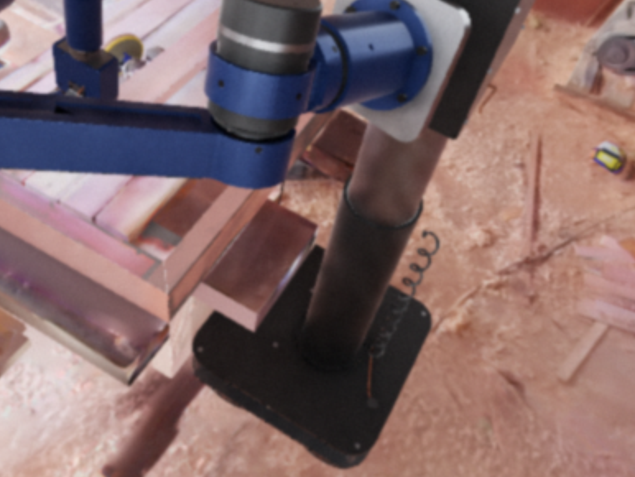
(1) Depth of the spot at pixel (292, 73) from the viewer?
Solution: I'd say 50.7 centimetres.
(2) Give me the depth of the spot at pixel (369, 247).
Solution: Maybe 119.4 centimetres.
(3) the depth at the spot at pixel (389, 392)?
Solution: Depth: 160.3 centimetres.
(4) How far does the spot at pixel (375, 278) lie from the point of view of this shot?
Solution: That's 128.5 centimetres.
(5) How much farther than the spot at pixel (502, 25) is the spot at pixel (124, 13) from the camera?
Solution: It's 73.1 centimetres farther away.
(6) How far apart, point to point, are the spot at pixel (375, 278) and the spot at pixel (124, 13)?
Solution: It comes to 84.0 centimetres.
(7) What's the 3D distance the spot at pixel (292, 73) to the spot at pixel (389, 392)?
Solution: I get 123.3 centimetres.
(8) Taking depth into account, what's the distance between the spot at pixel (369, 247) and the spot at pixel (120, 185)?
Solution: 47.3 centimetres
